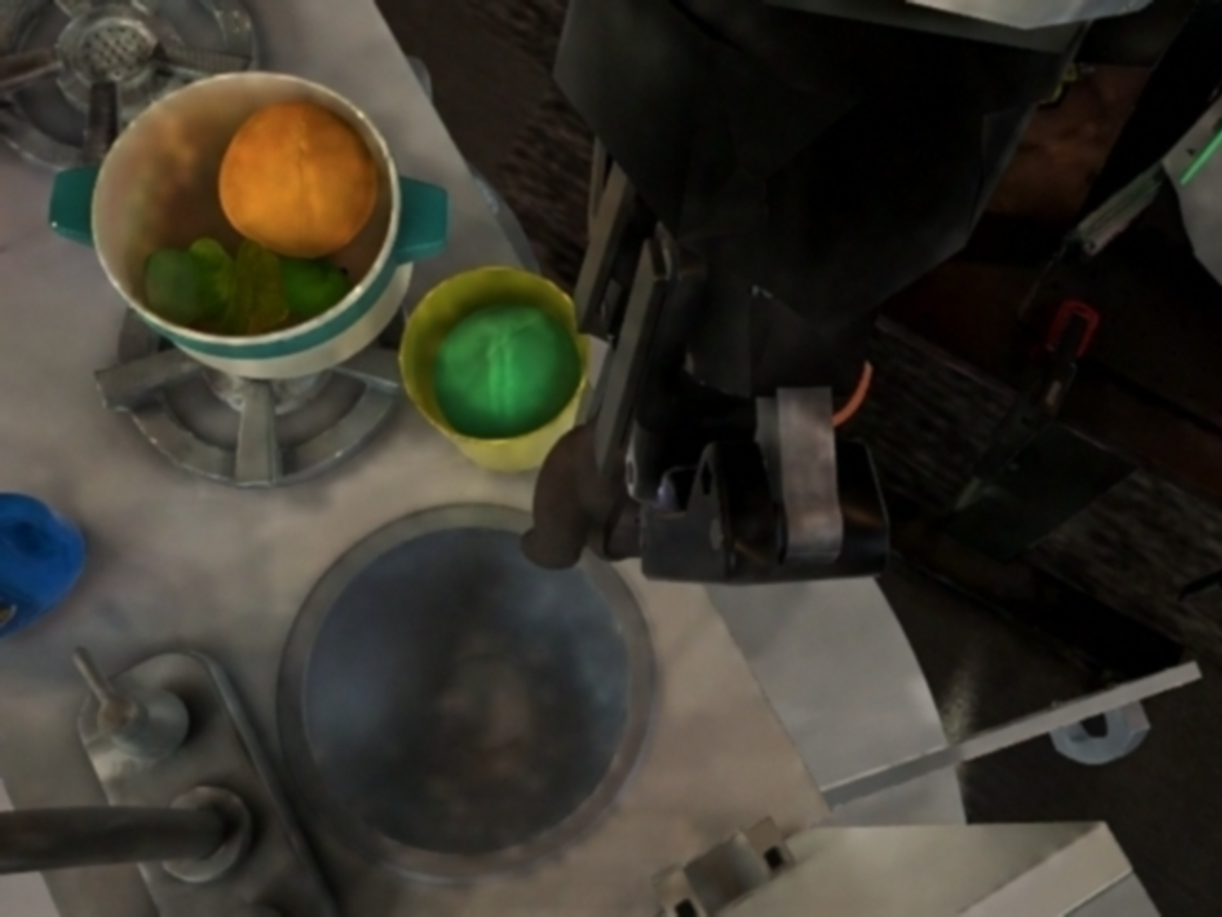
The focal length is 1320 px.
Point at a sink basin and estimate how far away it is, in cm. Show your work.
Location: (533, 703)
Edge pixels: (306, 596), (623, 796)
Span in the image = sqrt((623 - 306)^2 + (796 - 596)^2) = 375 px
Physical span ≈ 16.6 cm
Depth = focal length * physical span / span in the image = 1320 * 16.6 / 375 = 58.4 cm
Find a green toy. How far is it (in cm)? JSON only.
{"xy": [302, 283], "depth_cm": 56.4}
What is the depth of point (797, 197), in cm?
18.2
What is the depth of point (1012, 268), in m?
1.026
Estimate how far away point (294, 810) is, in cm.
56.5
